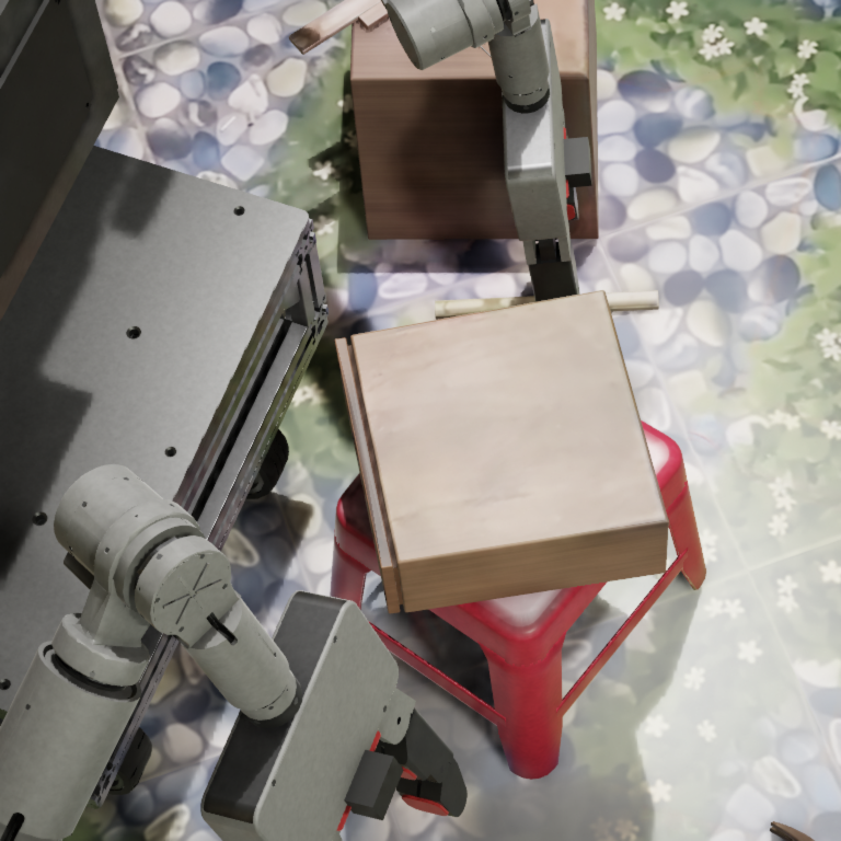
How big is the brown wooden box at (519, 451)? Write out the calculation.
True size ≈ 24.3 cm
Edge pixels: (361, 480), (643, 429)
Apparent size = sqrt((643 - 361)^2 + (480 - 429)^2) = 287 px
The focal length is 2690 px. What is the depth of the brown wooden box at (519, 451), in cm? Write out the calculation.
Depth = focal length * true size / apparent size = 2690 * 24.3 / 287 = 227.8 cm
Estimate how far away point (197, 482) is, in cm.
226.5
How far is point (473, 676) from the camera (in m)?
2.57
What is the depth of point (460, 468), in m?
2.27
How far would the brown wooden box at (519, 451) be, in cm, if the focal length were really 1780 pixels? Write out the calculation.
Depth = focal length * true size / apparent size = 1780 * 24.3 / 287 = 150.7 cm
